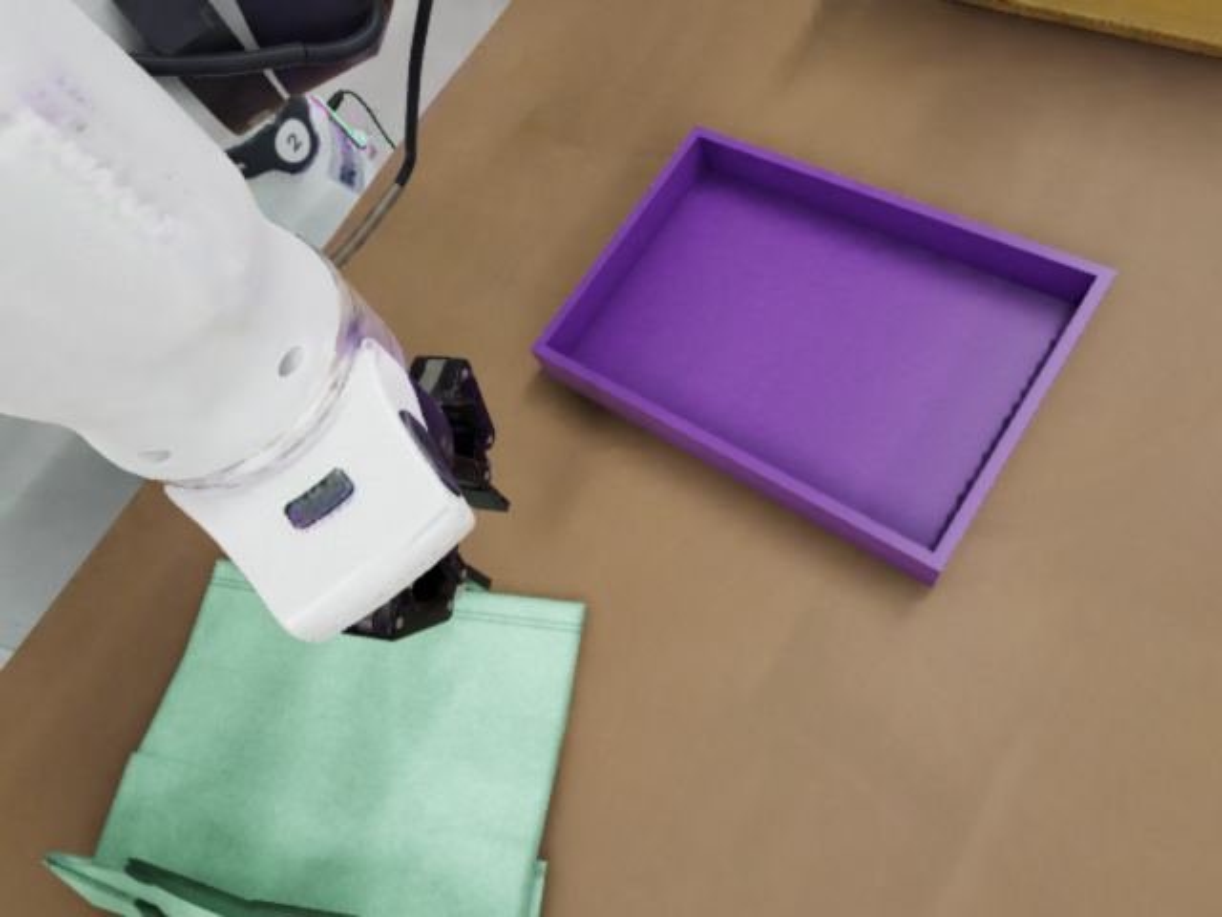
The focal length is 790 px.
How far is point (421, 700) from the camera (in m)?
0.511
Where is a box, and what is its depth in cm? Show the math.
Position in the image: (724, 270)
Edges: (631, 212), (1025, 429)
Span in pixels = sqrt((1025 - 631)^2 + (429 - 212)^2) = 450 px
Actual span: about 30.1 cm
Distance = focal length * actual span / span in pixels = 790 * 30.1 / 450 = 52.8 cm
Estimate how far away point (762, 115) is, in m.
0.622
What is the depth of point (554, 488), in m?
0.548
